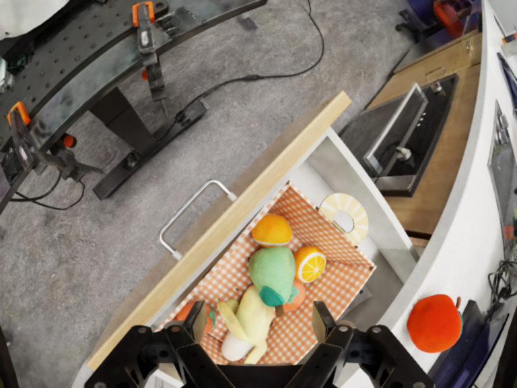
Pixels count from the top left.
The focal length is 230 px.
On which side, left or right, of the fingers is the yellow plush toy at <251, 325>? left
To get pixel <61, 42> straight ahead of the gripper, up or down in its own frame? up
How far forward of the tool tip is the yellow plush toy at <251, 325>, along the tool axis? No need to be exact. 12 centimeters
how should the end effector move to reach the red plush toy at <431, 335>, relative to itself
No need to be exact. right by 21 centimeters, then down by 9 centimeters, then forward by 3 centimeters
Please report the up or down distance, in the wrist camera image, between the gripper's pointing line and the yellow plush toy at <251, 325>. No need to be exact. down by 9 centimeters
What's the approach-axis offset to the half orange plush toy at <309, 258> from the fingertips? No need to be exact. 15 centimeters
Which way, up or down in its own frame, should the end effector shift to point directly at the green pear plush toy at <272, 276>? down
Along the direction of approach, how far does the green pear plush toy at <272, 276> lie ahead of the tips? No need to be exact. 11 centimeters
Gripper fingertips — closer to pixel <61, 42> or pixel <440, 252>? pixel <440, 252>
